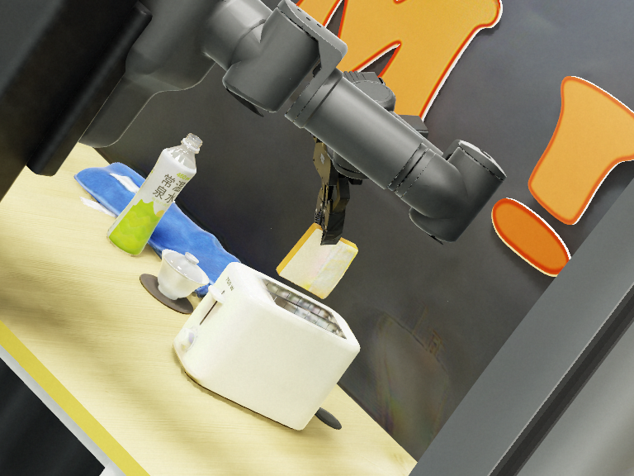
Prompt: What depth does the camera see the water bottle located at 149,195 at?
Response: 14.6ft

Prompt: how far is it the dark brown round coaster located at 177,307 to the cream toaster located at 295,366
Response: 1.0ft

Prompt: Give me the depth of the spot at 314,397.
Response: 13.9ft

